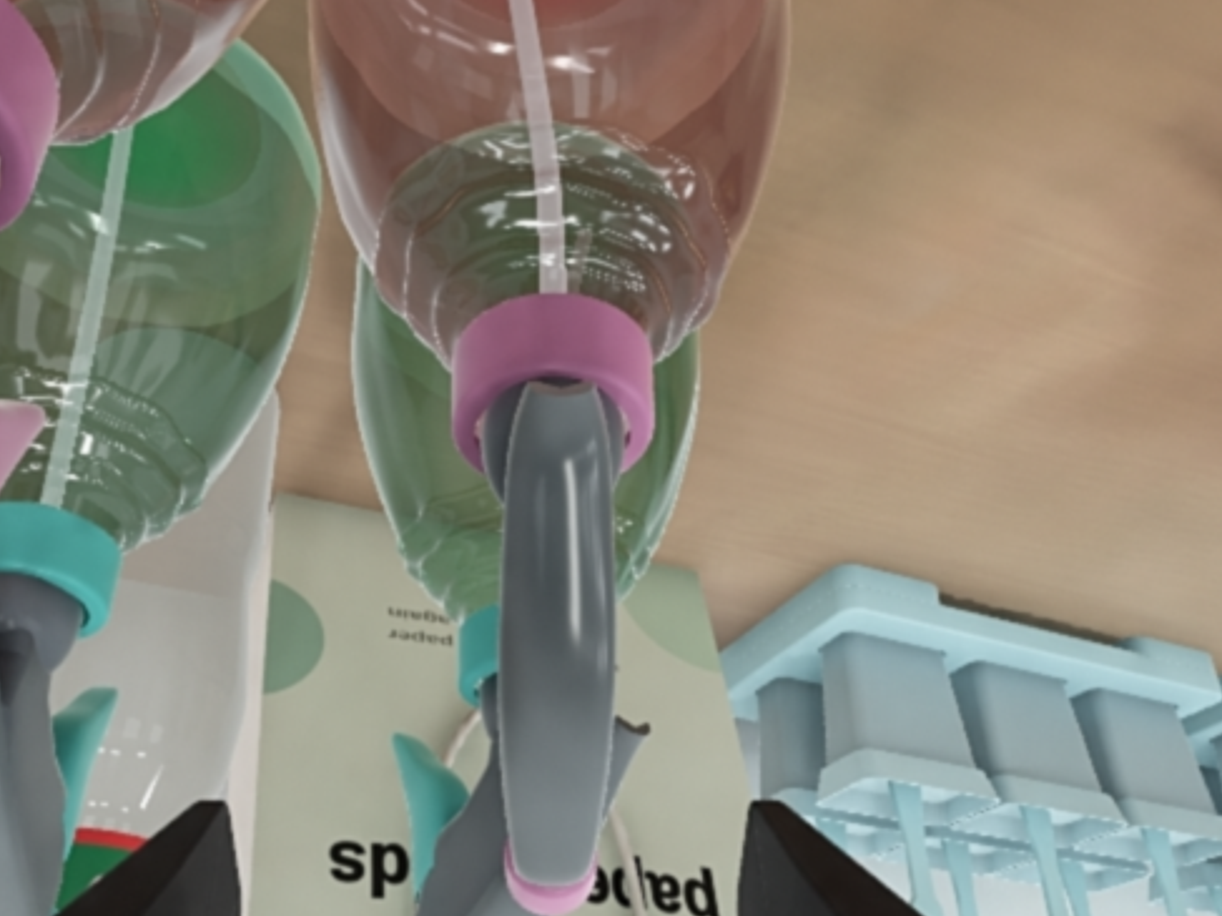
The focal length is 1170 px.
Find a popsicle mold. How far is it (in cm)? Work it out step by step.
Location: (907, 681)
Opposite edges: (823, 697), (955, 699)
Span in the image = sqrt((955 - 823)**2 + (699 - 697)**2) = 132 px
Actual span ~ 5.4 cm
Depth = focal length * actual span / span in the image = 1170 * 5.4 / 132 = 47.9 cm
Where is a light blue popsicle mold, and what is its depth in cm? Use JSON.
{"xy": [1085, 661], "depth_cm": 48.2}
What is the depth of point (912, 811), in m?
0.442
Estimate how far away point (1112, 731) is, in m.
0.492
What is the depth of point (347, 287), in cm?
33.4
